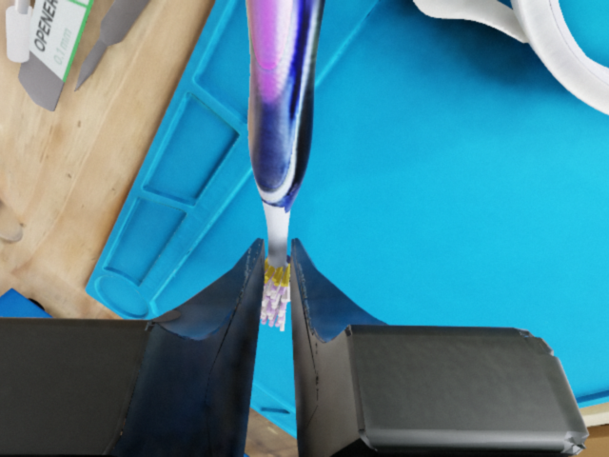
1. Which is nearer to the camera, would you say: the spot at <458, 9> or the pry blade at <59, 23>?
the spot at <458, 9>
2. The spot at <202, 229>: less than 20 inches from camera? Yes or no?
yes
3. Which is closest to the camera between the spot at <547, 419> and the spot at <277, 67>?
the spot at <547, 419>
